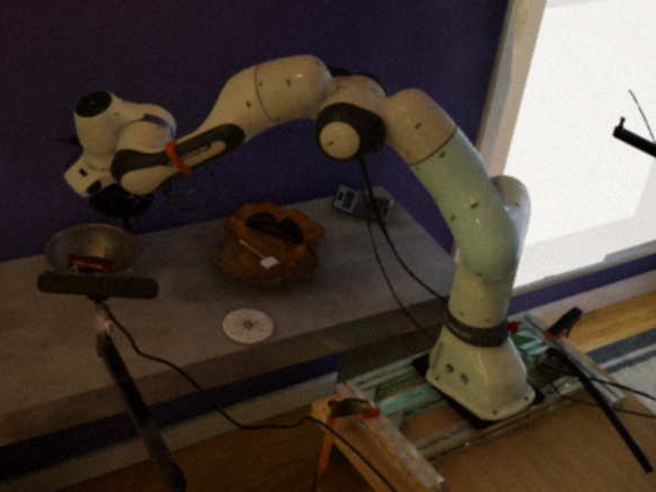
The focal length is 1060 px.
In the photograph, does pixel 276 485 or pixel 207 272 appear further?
pixel 276 485

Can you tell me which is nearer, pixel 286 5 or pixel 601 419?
pixel 601 419

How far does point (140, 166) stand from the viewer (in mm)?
1873

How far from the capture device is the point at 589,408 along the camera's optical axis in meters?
2.109

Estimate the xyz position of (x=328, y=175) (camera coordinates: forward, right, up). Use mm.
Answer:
(2678, 2, 176)

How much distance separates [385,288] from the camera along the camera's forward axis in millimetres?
2392

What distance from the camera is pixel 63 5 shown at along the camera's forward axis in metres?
2.061

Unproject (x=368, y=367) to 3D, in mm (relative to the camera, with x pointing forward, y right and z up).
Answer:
(2907, 111, -332)

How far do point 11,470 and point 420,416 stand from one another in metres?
1.206

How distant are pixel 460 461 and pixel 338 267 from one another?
63.8 cm

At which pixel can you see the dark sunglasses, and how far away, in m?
[256, 220], 2.460 m

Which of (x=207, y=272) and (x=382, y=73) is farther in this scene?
(x=382, y=73)

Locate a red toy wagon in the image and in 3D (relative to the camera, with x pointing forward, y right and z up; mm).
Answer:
(78, 265), at (2247, -524, -42)

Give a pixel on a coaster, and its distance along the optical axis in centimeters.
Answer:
(248, 324), 223.0 centimeters

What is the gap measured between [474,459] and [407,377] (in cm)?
21.8

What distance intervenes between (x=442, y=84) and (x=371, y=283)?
23.85 inches

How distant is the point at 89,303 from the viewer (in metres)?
2.241

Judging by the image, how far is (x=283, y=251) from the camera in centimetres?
244.3

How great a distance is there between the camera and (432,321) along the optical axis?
7.970ft

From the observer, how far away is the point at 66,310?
87.22 inches
